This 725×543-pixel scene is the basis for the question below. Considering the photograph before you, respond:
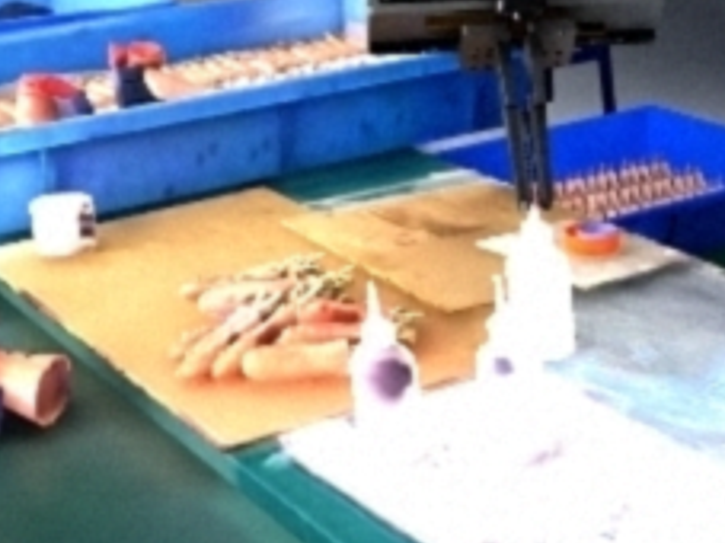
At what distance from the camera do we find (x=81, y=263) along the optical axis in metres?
1.200

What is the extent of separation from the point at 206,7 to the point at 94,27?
115 millimetres

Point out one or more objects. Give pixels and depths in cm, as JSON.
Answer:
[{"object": "large blue tray", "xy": [445, 97], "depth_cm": 144.0}]

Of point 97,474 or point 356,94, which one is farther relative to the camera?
point 356,94

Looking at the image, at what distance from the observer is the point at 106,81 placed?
1.598 meters

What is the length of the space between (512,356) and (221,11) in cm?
89.8

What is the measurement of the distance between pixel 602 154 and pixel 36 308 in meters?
1.350

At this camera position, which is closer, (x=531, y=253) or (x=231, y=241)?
(x=531, y=253)

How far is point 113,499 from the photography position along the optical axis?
0.901 m

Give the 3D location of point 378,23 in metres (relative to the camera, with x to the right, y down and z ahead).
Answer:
(0.009, -0.133, 0.918)

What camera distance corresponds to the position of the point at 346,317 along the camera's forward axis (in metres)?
1.003

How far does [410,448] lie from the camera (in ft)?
2.877

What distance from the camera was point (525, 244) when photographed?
0.894 metres

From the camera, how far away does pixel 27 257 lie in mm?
1220

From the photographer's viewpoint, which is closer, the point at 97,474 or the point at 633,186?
the point at 97,474

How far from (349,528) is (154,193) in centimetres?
56.6

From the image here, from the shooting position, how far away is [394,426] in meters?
0.869

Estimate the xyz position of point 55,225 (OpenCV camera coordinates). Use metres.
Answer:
(-0.213, -0.032, 1.205)
